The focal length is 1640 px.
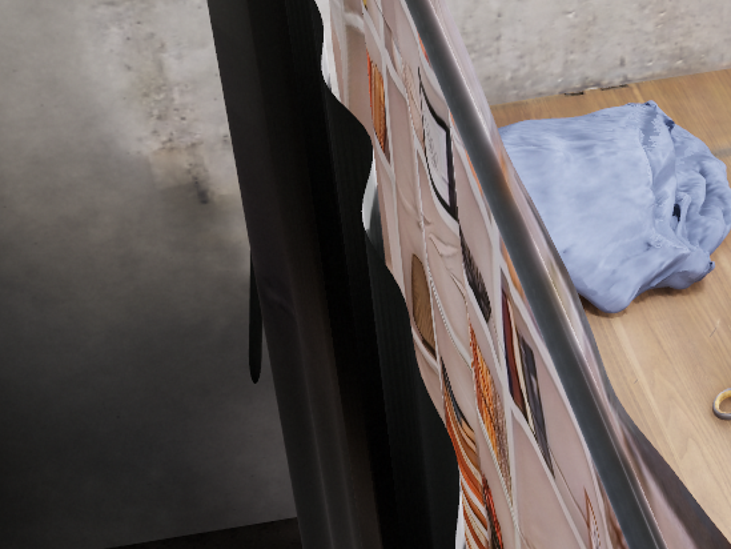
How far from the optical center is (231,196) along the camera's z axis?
8.732 ft

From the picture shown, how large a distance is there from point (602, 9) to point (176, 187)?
2.389ft

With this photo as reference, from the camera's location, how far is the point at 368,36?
1.720 m

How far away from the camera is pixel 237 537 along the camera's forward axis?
122.72 inches

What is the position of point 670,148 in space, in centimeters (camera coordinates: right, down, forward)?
(42.3, -17.4, 227.1)

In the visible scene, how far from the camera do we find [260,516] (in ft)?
10.216

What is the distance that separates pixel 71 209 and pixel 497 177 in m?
1.671

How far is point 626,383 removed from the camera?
6.871 feet

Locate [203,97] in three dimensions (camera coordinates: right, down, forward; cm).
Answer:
(-25.1, -27.2, 254.3)

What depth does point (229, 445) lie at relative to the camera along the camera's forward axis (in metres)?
2.993

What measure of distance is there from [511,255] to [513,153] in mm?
1249

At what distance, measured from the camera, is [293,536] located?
3.106 metres

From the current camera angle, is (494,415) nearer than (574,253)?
Yes

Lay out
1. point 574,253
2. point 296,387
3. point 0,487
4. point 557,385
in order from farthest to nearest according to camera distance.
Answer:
point 0,487
point 296,387
point 574,253
point 557,385

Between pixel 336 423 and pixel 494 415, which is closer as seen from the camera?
pixel 494 415

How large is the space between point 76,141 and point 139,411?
0.572m

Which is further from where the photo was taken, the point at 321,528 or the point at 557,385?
the point at 321,528

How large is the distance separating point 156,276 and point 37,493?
21.17 inches

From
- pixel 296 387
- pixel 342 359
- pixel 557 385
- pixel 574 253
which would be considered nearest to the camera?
pixel 557 385

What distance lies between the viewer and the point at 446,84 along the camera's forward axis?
1158mm

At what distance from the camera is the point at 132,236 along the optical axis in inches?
105.67

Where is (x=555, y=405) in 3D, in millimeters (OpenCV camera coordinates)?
(127, 87, 1089)

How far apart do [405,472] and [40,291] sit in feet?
5.424
